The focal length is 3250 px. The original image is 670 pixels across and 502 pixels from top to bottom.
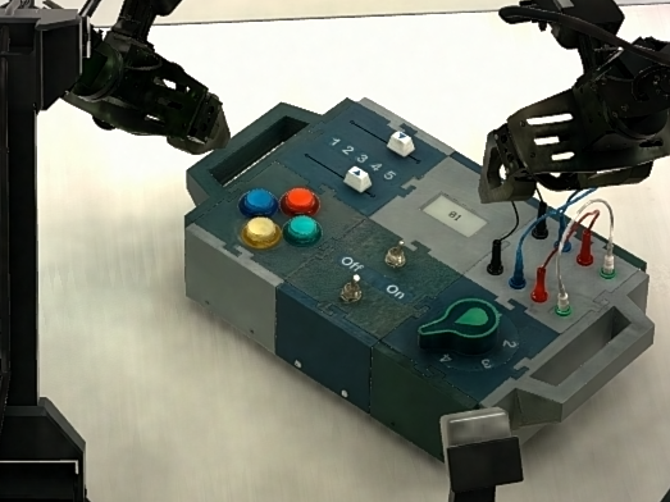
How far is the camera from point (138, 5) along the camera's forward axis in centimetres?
253.1

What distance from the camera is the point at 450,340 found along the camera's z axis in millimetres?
2513

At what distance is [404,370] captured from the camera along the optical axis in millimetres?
2509

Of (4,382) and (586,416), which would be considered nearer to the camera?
(4,382)

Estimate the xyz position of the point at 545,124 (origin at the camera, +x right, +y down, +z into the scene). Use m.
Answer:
(0.149, -0.089, 2.300)

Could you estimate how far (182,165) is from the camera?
2806mm

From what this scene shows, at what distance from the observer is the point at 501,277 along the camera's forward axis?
101.68 inches

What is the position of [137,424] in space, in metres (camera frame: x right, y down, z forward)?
(-0.157, 0.138, 2.582)

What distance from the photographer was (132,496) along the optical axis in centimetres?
252.6

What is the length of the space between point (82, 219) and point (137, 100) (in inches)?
9.26

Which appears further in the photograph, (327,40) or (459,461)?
(327,40)

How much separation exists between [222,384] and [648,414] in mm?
343

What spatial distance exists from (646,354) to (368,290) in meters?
0.245

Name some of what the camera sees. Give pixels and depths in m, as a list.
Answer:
- white patch cable (561, 288): 2.533 m

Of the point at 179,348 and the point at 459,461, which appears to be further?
the point at 179,348

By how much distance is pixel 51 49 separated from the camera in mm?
2119

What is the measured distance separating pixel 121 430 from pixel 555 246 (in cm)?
37.7

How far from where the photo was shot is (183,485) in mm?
2534
